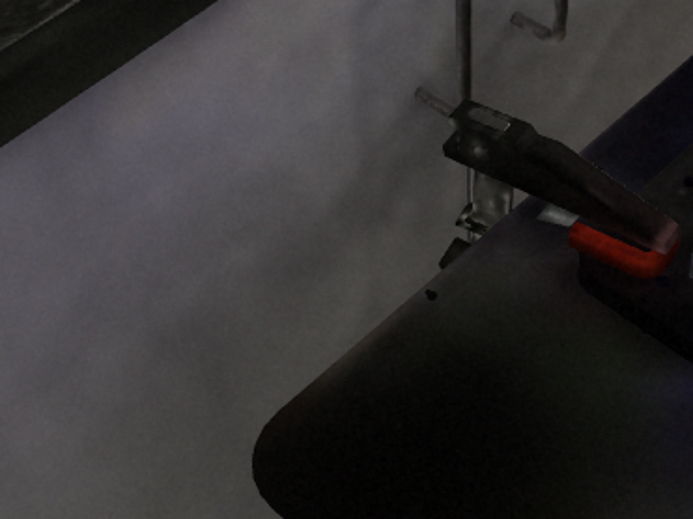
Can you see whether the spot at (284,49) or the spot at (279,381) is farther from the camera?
spot at (279,381)
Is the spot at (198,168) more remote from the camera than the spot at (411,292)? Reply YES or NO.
NO.
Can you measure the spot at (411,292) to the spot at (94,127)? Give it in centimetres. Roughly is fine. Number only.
33
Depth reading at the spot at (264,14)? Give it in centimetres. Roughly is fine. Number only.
64
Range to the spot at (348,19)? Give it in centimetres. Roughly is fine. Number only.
69
